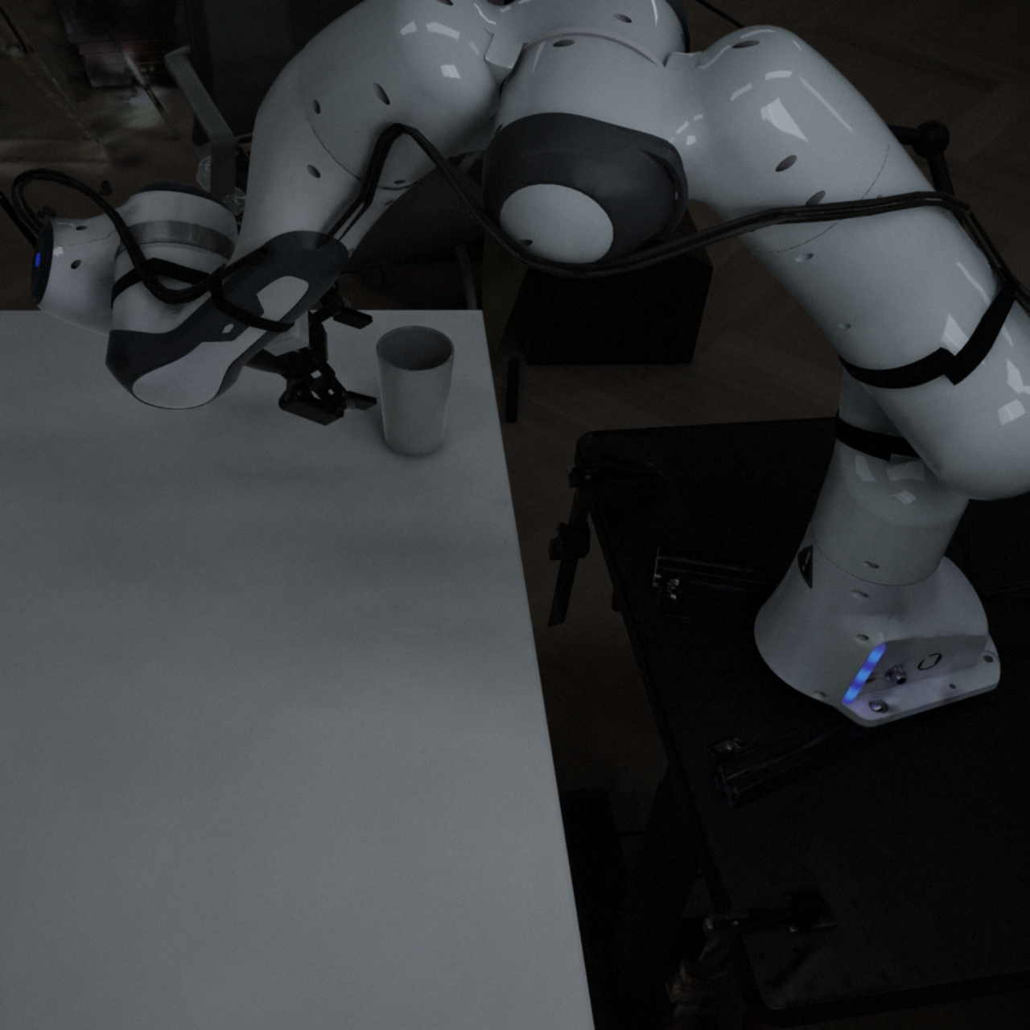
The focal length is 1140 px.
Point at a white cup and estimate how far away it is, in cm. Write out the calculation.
Location: (407, 392)
Opposite edges: (415, 326), (415, 454)
Span in the image = 454 − 326 = 128 px
Physical span ≈ 14.5 cm
Distance = focal length × physical span ÷ span in the image = 1140 × 14.5 ÷ 128 = 129.1 cm
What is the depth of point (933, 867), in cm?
94.2
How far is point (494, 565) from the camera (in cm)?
119.8
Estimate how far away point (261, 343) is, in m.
0.859
